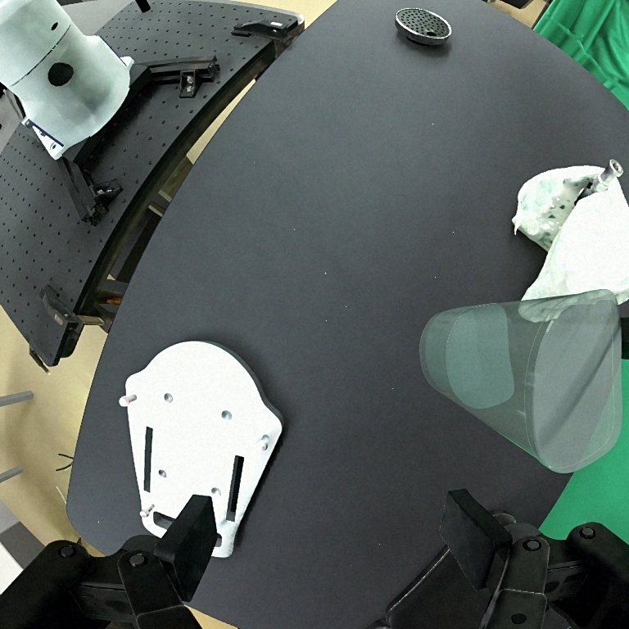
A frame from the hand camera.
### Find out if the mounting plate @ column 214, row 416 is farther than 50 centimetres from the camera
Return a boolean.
False

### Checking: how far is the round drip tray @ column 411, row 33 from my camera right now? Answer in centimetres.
30.6 centimetres.

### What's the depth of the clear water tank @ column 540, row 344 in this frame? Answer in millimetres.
116 millimetres.

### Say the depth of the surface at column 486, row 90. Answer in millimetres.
334 millimetres.

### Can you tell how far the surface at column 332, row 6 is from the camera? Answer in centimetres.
34.4 centimetres.

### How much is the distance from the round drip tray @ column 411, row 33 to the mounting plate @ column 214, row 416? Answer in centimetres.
57.9 centimetres.

